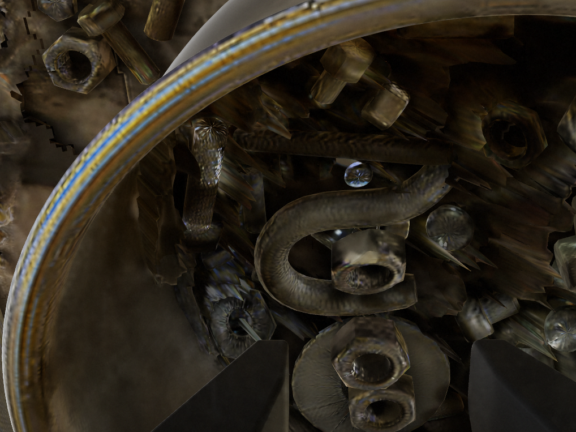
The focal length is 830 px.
lateral delta fingertips to the hex bolt near (116, 35)
Tell me briefly.
Answer: Should be 53 mm to the left.
Is the robot's tool lined up with the hex nut near (84, 80), allowing 30 mm of error?
Answer: no
What move in the gripper's own frame would carry the fingertips to pixel (308, 139)? Reply in plain English.
Answer: 9 mm to the left, 18 mm up and 55 mm forward from the fingertips.
Could you tell me the side and height adjustment to line the gripper up with pixel (342, 181)? Tell me briefly.
Answer: Approximately 3 mm to the left and 9 mm up.
For the tool to point directly at the hex bolt near (116, 35), does it move up or down in the camera picture? Answer in a sentence.
Answer: Shift up, then it points at the hex bolt near (116, 35).
How far must I push the gripper forward so the fingertips line up with pixel (342, 181)? Tell me briefly.
Answer: 59 mm from the fingertips.
